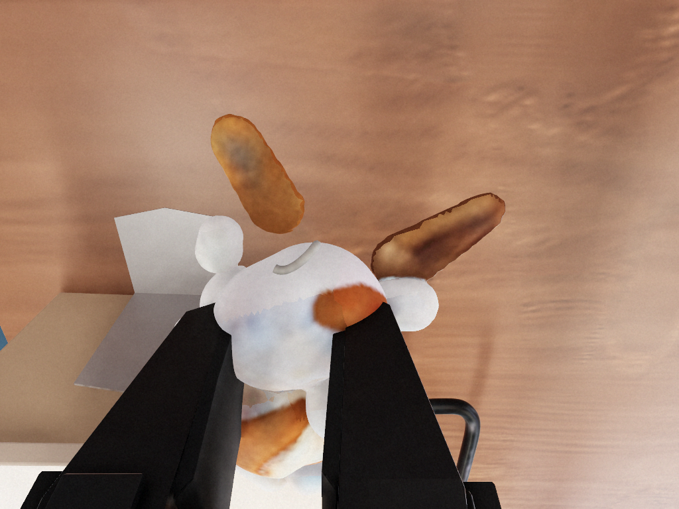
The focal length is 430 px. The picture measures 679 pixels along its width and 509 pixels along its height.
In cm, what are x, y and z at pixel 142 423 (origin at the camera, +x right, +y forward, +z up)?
(-2.6, 5.8, -2.3)

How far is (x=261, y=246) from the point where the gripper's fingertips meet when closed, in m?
0.123

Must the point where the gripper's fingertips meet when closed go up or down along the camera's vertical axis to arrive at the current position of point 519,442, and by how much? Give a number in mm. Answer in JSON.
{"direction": "down", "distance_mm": 105}

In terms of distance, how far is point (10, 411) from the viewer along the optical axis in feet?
0.499

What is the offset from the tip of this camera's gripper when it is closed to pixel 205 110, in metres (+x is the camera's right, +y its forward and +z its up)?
(-0.045, 0.088, 0.074)

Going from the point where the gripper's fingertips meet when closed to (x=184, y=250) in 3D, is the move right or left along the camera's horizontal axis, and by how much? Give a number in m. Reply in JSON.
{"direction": "left", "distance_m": 0.065}

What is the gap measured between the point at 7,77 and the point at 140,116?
0.167ft

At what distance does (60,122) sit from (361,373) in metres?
0.179

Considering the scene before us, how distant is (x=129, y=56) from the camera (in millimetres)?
166

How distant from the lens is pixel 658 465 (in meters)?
0.287

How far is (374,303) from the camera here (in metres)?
0.077

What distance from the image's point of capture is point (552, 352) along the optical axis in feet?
0.784

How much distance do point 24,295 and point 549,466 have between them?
0.330 meters

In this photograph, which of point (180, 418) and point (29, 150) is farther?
point (29, 150)

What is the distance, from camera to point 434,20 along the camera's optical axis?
0.161m

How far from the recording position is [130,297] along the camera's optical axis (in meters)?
0.216

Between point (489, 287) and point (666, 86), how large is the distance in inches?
4.34

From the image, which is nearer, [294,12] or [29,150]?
[294,12]

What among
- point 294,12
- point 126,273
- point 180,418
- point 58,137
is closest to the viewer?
point 180,418

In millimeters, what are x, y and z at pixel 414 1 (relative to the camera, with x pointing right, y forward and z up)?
(27, 158, 93)

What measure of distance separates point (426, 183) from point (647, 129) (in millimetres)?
94

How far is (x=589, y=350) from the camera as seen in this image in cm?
23.8

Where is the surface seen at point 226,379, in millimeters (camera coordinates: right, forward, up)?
(-18, 69, -20)

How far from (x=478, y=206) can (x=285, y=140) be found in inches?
4.77

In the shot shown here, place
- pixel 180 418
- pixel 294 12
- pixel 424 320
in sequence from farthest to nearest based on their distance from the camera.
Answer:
pixel 294 12 → pixel 424 320 → pixel 180 418

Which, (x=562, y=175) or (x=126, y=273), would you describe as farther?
(x=126, y=273)

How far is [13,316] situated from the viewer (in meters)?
0.225
